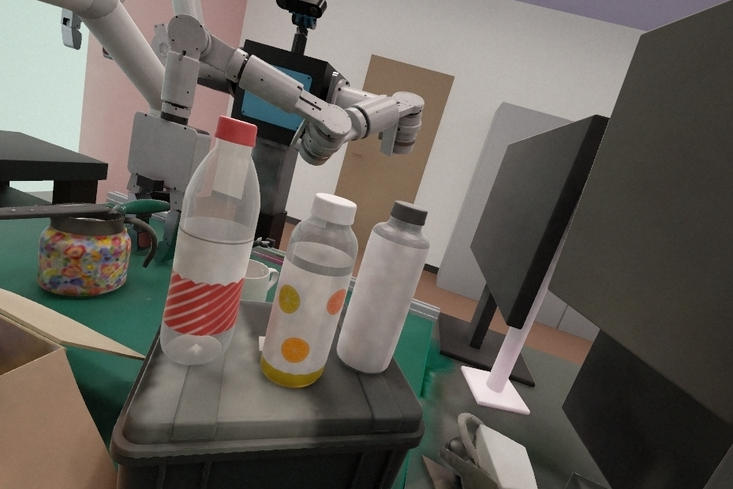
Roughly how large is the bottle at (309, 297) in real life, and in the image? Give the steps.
Actual size: about 16.0 cm
Edges: (285, 386), (330, 222)
Size in pixels = sqrt((330 - 285)^2 + (386 - 222)^2) = 170 px
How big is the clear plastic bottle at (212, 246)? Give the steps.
Actual size: about 19.9 cm
Edges: (189, 364), (234, 143)
Size in pixels = sqrt((234 - 189)^2 + (364 - 143)^2) = 226 px
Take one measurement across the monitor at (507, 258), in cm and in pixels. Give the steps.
Actual size: about 48.9 cm
Edges: (465, 363), (562, 125)
Size in pixels = sqrt((562 - 465)^2 + (363 - 125)^2) = 257 px
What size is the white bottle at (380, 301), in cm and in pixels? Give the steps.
Actual size: about 17.1 cm
Edges: (357, 372), (406, 222)
Size in pixels = sqrt((406 - 357)^2 + (372 - 222)^2) = 158 px
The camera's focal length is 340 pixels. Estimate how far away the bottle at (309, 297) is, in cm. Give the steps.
Distance from the camera = focal length * actual size / size in pixels = 340 * 16.0 / 170 = 32.0 cm
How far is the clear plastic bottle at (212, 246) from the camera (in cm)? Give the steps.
Distance from the camera = focal length * actual size / size in pixels = 340 * 19.9 / 226 = 29.9 cm
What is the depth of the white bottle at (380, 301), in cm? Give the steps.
Distance from the camera = focal length * actual size / size in pixels = 340 * 17.1 / 158 = 36.8 cm
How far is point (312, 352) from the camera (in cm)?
31.7
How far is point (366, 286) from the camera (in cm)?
35.8
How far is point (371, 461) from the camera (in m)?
0.339
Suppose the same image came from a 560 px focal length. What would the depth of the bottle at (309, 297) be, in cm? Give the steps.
Distance from the camera = focal length * actual size / size in pixels = 560 * 16.0 / 170 = 52.7 cm
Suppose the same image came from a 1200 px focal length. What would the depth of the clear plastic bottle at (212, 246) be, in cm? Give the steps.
Distance from the camera = focal length * actual size / size in pixels = 1200 * 19.9 / 226 = 105.7 cm
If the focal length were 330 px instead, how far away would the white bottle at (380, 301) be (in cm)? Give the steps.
Distance from the camera = focal length * actual size / size in pixels = 330 * 17.1 / 158 = 35.7 cm
